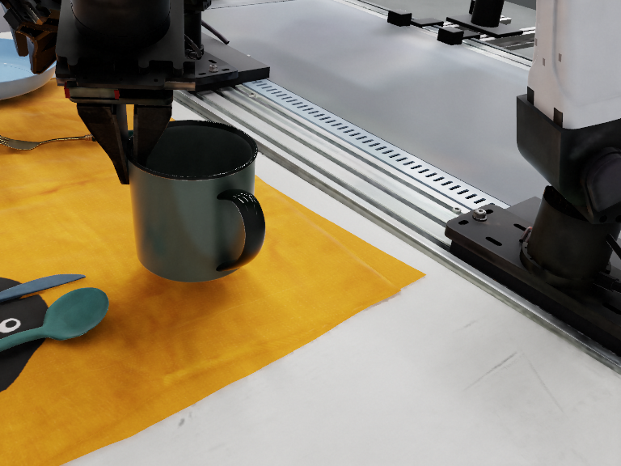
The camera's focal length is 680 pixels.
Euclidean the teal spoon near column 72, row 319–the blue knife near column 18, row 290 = 5 centimetres
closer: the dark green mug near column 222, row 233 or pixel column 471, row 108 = the dark green mug near column 222, row 233
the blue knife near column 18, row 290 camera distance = 49 centimetres
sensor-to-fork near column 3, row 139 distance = 69 centimetres
